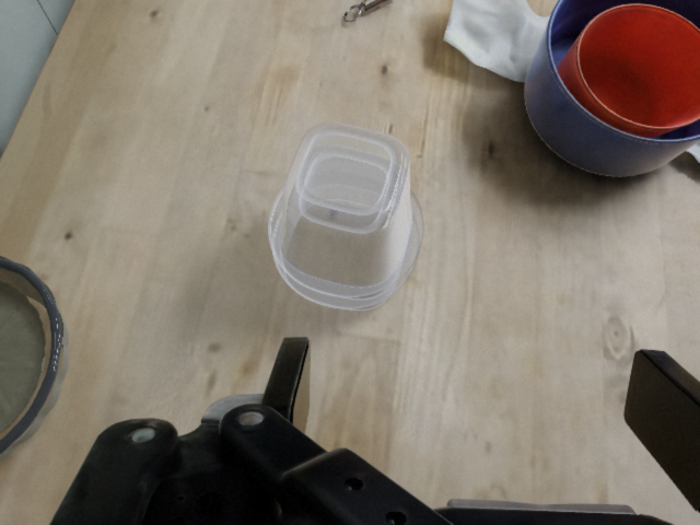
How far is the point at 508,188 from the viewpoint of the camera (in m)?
0.324

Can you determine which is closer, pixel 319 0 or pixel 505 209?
pixel 505 209

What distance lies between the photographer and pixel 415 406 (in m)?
0.274

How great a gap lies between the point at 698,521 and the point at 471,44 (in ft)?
0.909

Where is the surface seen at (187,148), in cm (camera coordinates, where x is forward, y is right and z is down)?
(33.2, -9.4, -6.6)

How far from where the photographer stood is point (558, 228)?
314 mm

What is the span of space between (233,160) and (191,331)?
0.338ft

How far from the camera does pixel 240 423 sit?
105mm

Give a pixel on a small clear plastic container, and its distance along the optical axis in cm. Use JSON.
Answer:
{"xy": [365, 196], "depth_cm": 22.8}

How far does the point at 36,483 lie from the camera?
0.845ft

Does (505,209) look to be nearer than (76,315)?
No

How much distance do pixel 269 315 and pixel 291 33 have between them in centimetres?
19.1

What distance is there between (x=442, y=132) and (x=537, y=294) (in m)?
0.111

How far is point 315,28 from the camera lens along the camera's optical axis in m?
0.371

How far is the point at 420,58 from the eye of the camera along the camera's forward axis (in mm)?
362

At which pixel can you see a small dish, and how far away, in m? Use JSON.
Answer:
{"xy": [26, 370], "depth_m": 0.270}

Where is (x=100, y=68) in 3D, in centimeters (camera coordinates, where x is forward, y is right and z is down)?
(35.5, -15.5, -12.0)

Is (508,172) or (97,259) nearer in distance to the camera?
(97,259)

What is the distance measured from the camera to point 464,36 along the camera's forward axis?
348 mm
